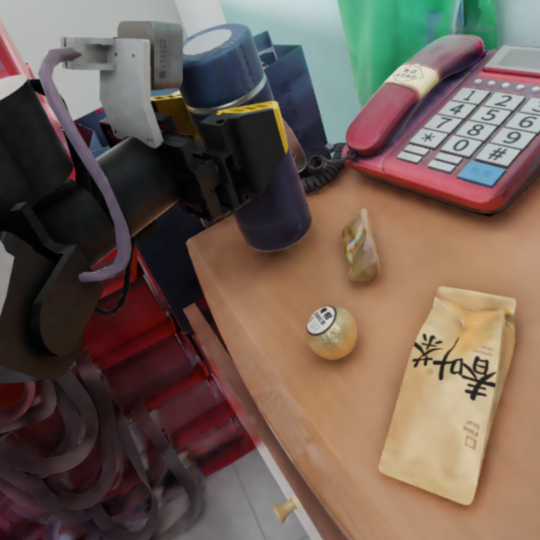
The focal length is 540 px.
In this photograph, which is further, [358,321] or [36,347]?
[358,321]

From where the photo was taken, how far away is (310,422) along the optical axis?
0.370 metres

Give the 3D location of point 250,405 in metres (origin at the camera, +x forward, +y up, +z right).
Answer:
(0.430, -0.100, -0.017)

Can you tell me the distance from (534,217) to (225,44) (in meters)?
0.280

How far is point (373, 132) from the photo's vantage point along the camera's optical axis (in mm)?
497

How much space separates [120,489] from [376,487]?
601 mm

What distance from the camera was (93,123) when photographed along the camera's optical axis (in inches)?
21.95

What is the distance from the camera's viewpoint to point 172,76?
12.54 inches

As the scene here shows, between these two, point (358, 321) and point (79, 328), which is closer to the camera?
point (79, 328)

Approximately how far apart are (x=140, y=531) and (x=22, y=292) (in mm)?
656

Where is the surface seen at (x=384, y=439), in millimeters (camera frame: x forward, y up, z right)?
(350, -99, 67)

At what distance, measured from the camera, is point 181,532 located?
80.7 cm

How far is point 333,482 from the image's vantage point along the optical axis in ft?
1.129

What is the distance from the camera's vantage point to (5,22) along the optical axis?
4.533ft

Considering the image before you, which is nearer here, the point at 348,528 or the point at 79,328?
the point at 79,328

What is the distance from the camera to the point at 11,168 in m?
0.266

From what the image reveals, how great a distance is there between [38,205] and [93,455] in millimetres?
542
